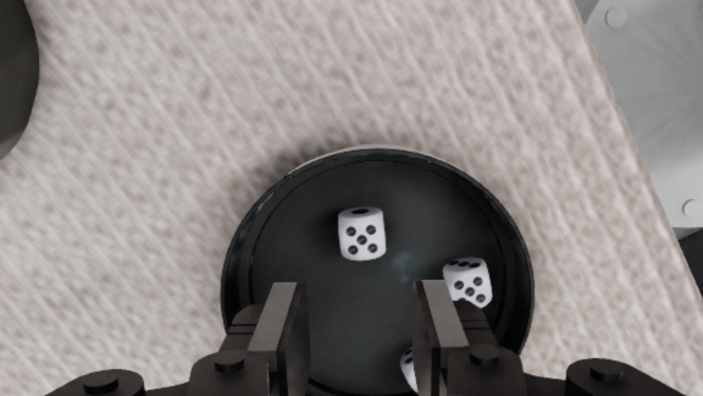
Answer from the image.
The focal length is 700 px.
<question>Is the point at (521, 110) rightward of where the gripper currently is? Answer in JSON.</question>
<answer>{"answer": true}</answer>
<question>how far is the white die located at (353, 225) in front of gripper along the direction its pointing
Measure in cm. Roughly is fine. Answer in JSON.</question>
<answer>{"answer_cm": 3}</answer>
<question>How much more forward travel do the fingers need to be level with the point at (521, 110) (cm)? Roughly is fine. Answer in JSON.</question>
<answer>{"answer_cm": 5}</answer>
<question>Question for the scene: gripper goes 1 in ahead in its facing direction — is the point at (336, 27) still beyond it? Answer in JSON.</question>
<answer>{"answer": true}</answer>
